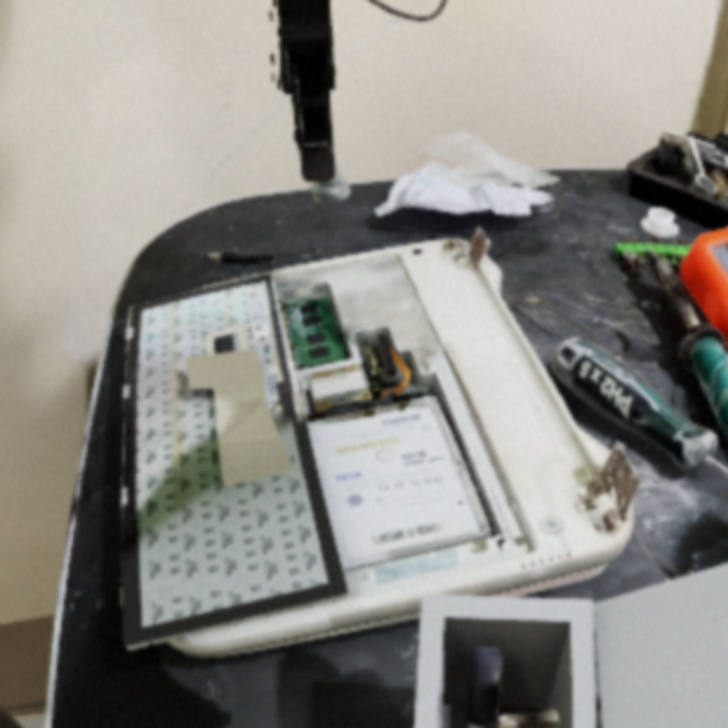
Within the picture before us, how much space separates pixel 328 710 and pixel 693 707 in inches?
6.04

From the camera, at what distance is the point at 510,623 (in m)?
0.237

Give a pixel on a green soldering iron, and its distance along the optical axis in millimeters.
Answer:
(715, 378), 405 millimeters

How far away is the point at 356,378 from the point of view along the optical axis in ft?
1.372

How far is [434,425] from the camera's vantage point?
386 millimetres

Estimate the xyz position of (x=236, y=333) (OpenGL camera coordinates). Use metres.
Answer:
(-0.074, 0.019, -0.447)

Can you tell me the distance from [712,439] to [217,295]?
304 mm

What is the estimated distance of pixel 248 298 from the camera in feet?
1.562

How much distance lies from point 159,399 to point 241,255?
0.615 feet

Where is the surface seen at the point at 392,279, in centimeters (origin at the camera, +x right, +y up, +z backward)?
(1.8, 5.4, -49.3)

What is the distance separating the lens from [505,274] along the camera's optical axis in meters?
0.536

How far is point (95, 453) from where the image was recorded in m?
0.421

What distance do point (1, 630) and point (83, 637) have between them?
1055 mm

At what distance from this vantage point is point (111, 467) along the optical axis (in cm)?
41.0

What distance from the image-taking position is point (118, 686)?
30.1 centimetres

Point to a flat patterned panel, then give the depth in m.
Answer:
(203, 493), 0.348 m
